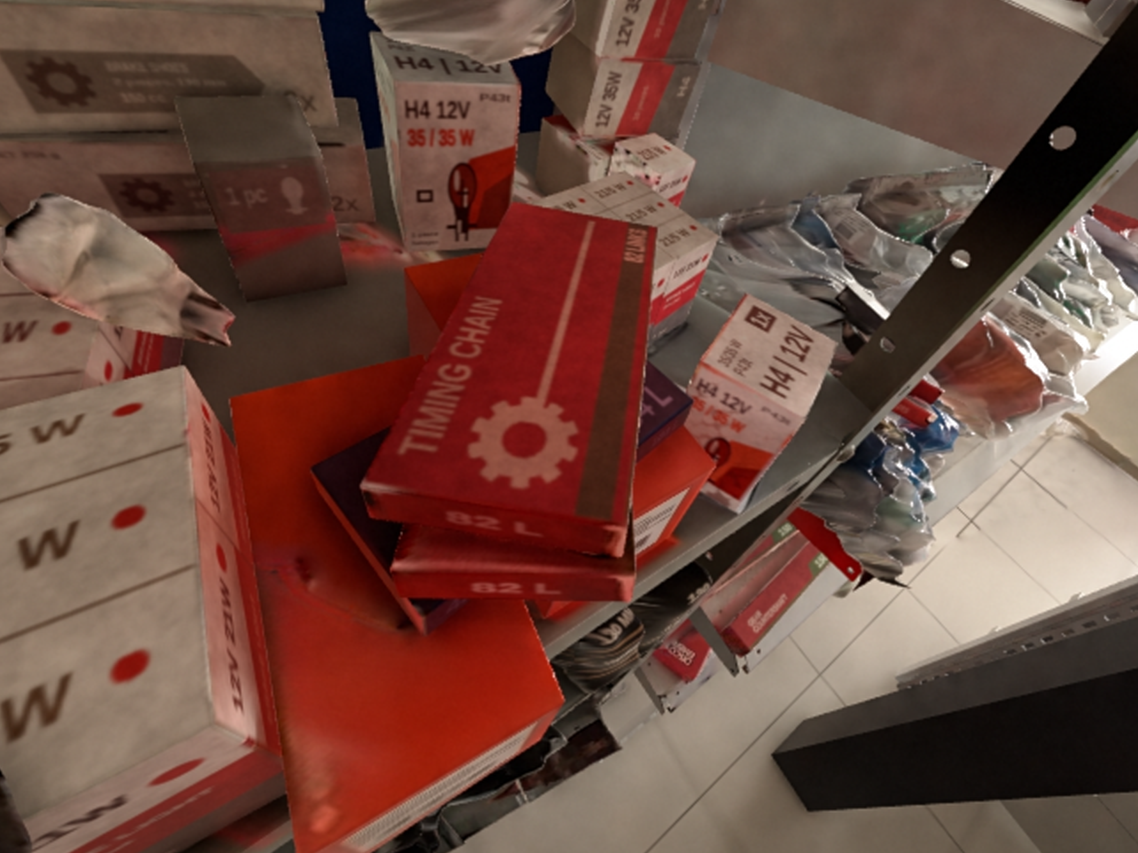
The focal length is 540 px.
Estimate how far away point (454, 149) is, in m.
0.28
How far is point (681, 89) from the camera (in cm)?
34.6
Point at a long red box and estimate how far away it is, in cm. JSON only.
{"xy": [541, 456], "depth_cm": 12.4}
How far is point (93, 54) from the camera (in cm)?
22.3
